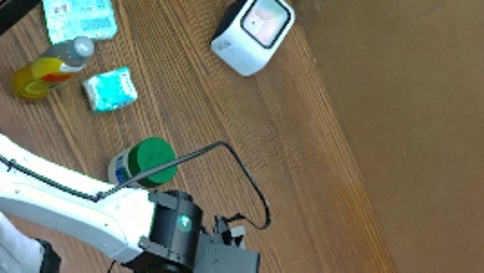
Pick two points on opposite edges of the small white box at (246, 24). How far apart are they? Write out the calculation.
Actual size ≈ 10.5 cm
Endpoints: (227, 9), (276, 48)
Size in the image = √((276 − 227)² + (48 − 9)²) = 63 px
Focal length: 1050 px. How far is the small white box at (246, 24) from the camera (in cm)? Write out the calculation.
Depth = focal length × actual size / size in the image = 1050 × 10.5 / 63 = 175.0 cm
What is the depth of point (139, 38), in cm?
164.9
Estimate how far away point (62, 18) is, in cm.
154.8
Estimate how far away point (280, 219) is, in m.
1.681
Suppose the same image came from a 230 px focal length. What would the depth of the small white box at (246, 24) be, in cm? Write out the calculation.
Depth = focal length × actual size / size in the image = 230 × 10.5 / 63 = 38.3 cm
